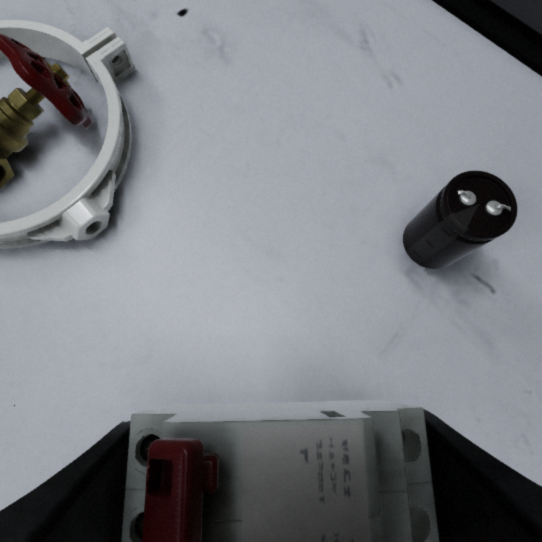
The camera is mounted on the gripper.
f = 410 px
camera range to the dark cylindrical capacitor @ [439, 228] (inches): 6.5
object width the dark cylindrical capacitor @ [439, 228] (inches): 1.0
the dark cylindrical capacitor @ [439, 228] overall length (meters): 0.053
